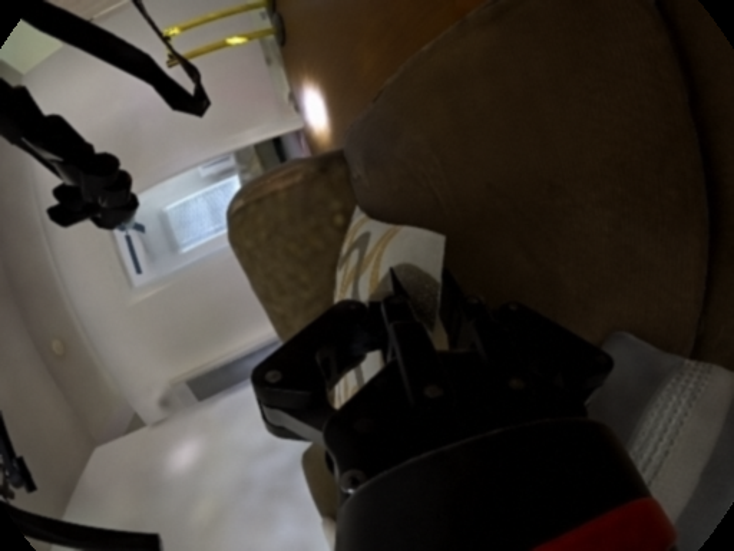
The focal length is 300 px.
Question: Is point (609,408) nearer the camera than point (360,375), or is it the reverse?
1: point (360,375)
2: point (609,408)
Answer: 2: point (609,408)

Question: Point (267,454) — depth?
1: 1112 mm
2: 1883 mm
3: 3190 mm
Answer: 1: 1112 mm

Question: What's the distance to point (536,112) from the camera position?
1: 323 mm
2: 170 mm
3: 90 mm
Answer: 2: 170 mm

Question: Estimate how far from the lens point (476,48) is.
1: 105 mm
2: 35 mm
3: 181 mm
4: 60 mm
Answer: 3: 181 mm

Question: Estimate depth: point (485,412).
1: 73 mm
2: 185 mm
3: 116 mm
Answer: 1: 73 mm

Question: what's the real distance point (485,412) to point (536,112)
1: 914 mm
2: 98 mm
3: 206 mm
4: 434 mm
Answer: 3: 206 mm

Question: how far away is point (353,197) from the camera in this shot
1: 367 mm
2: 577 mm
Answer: 2: 577 mm

